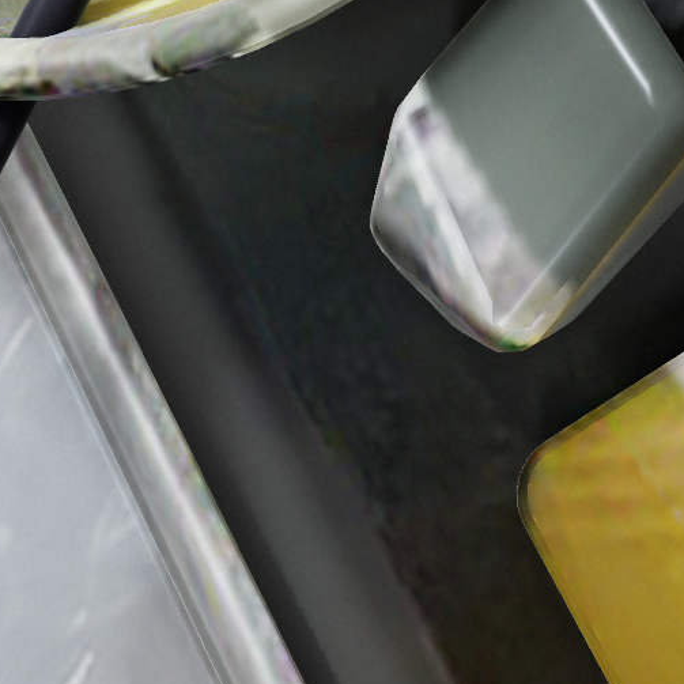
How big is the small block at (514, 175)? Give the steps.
Actual size ≈ 4.8 cm
Edge pixels: (413, 286), (656, 21)
Size in the image = √((656 − 413)² + (286 − 21)²) = 360 px
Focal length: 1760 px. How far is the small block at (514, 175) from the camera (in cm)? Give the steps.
Depth = focal length × actual size / size in the image = 1760 × 4.8 / 360 = 23.5 cm
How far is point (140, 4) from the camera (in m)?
0.257
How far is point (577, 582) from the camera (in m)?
0.245
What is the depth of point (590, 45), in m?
0.224
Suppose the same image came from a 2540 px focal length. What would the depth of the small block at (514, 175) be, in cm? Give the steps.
Depth = focal length × actual size / size in the image = 2540 × 4.8 / 360 = 33.9 cm
